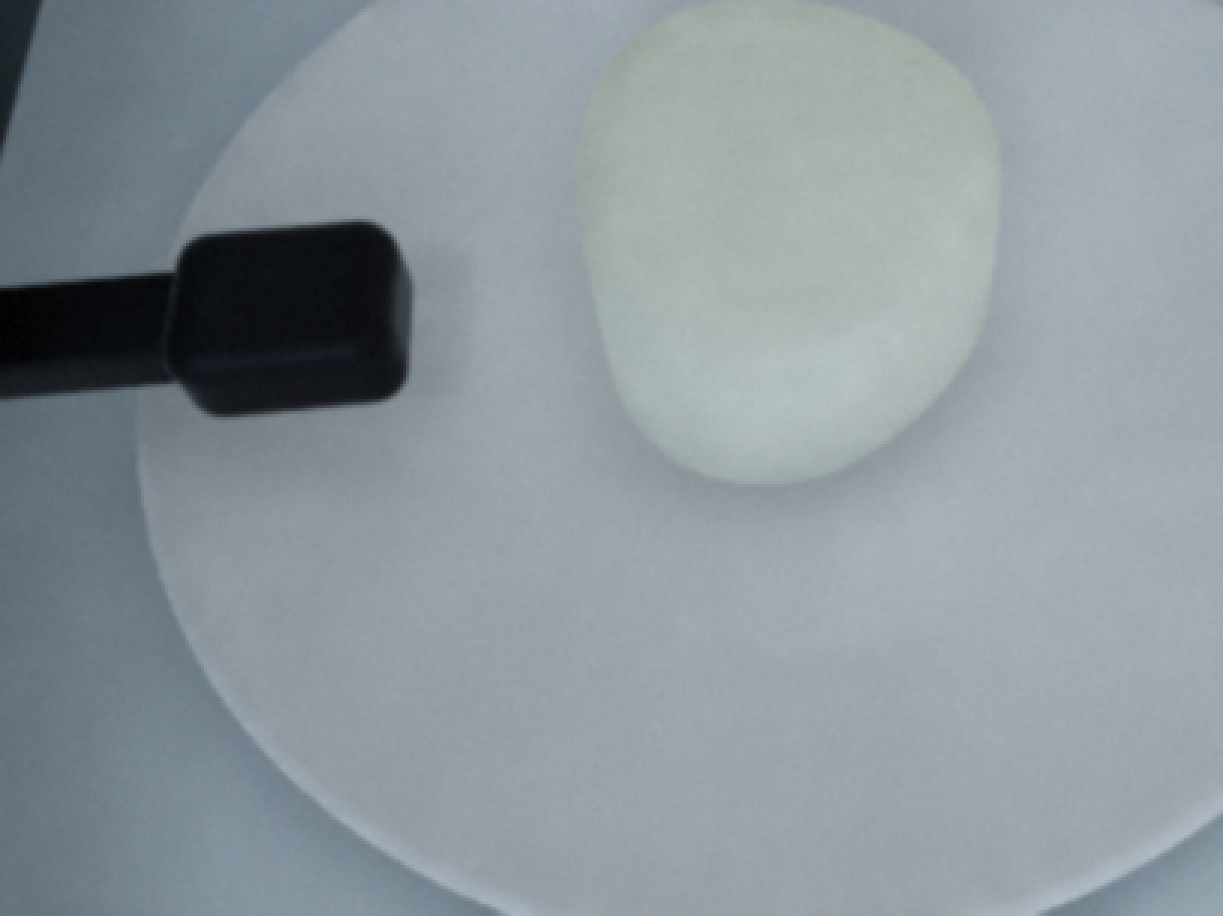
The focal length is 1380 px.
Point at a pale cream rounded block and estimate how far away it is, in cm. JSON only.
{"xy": [764, 322], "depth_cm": 14.6}
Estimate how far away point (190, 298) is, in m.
0.14
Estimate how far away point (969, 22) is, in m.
0.20
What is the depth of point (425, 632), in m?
0.15
